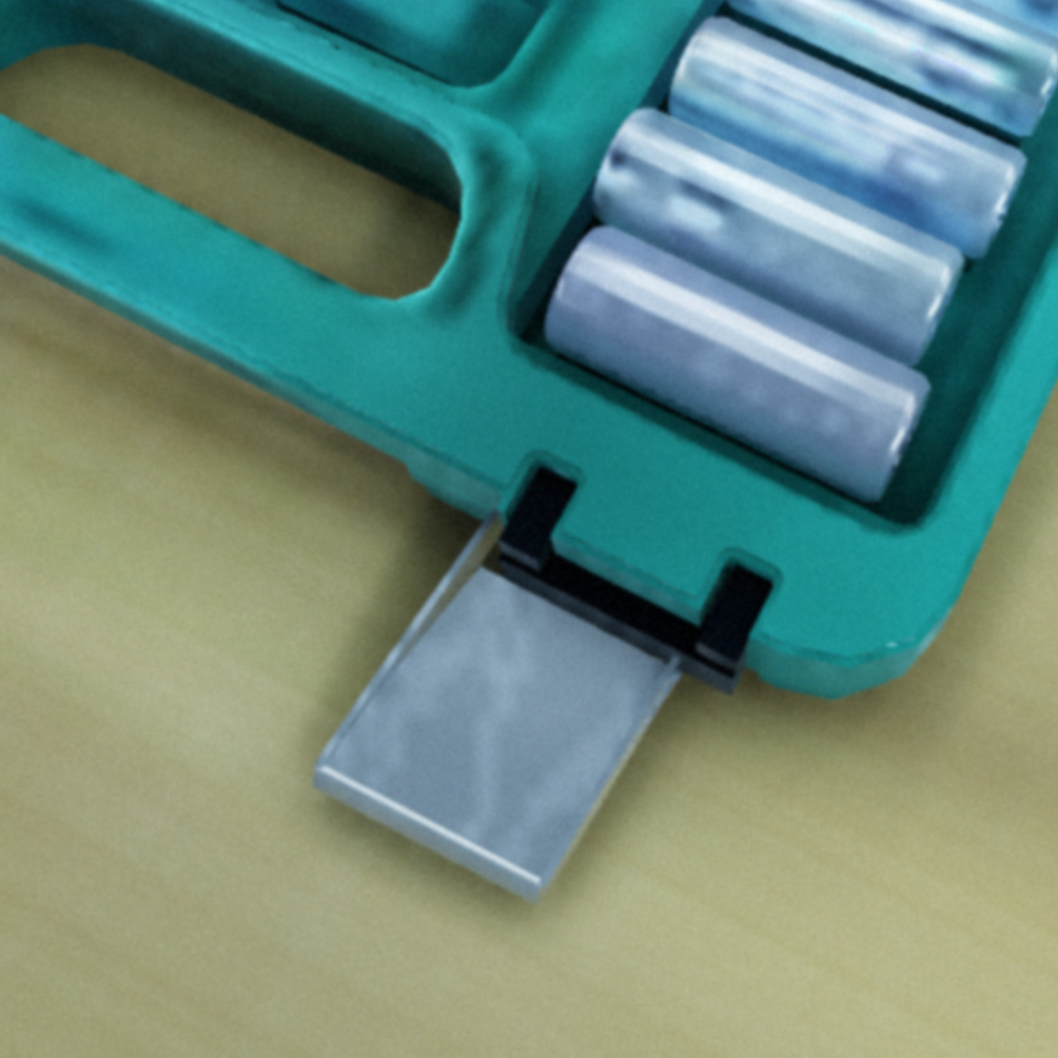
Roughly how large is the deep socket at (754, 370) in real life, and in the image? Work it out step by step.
Actual size ≈ 4.9 cm
Edge pixels: (559, 276), (908, 445)
Size in pixels = √((908 - 559)² + (445 - 276)²) = 388 px
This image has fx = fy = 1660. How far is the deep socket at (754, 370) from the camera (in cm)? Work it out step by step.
Depth = focal length × actual size / size in pixels = 1660 × 4.9 / 388 = 21.0 cm
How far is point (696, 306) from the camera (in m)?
0.21
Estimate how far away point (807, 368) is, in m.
0.21
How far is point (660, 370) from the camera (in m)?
0.21
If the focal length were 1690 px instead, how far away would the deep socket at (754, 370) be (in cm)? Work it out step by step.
Depth = focal length × actual size / size in pixels = 1690 × 4.9 / 388 = 21.3 cm
